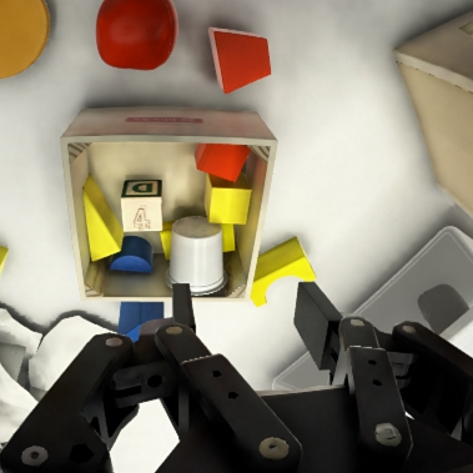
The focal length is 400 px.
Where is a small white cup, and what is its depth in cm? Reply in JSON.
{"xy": [190, 266], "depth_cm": 29.1}
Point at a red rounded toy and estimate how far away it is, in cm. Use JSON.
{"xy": [132, 44], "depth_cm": 20.2}
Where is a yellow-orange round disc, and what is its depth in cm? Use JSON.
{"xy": [16, 30], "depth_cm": 20.9}
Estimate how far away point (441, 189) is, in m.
0.309
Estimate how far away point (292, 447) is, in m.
0.071
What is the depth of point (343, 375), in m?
0.106
